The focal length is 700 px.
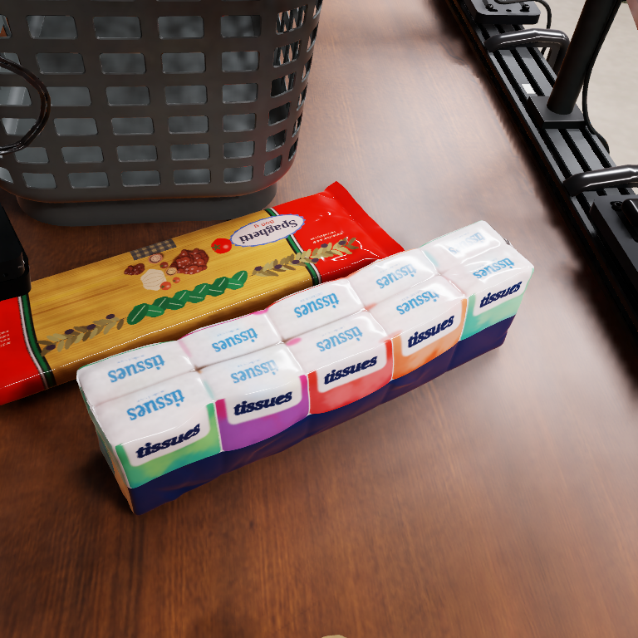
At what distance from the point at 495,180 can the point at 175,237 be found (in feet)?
0.918

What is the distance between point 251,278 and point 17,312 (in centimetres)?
14.9

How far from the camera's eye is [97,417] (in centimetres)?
32.9

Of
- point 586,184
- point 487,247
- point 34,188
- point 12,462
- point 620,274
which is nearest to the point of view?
point 12,462

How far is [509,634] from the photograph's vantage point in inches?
13.73

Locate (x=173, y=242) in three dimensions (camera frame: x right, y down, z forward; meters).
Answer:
(-0.103, -0.054, 0.495)

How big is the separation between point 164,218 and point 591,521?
0.359 m

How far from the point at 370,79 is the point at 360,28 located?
0.355 ft

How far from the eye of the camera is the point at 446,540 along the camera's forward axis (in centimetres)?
38.0

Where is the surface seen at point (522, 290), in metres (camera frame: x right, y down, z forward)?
(0.126, -0.018, 0.431)

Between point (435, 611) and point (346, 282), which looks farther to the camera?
point (346, 282)

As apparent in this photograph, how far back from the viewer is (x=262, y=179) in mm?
505

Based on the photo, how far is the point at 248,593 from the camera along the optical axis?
35.3 cm

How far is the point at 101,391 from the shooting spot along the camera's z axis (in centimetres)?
33.7

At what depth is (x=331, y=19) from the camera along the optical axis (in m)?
0.783

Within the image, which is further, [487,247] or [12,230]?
[487,247]

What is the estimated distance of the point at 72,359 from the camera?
16.51 inches

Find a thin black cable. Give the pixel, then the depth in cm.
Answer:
(589,127), 62.1 cm
